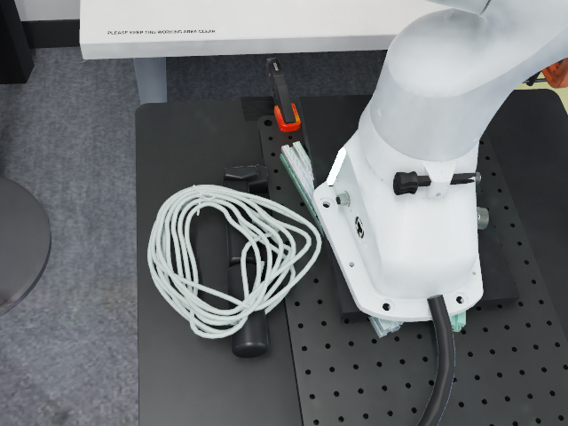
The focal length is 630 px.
Between the surface at x=437, y=248 and the surface at x=551, y=35, the one lying at greater depth is the surface at x=437, y=248.
Between the surface at x=89, y=294 and the surface at x=370, y=138, the one lying at greater depth is the surface at x=89, y=294.
Between the surface at x=330, y=242 and the surface at x=232, y=107, the one lying at greater depth is the surface at x=232, y=107.
From the lens, the surface at x=431, y=156 is about 23 inches away.
A string stretched from the surface at x=437, y=248 to the surface at x=232, y=107 would measure 14 inches.
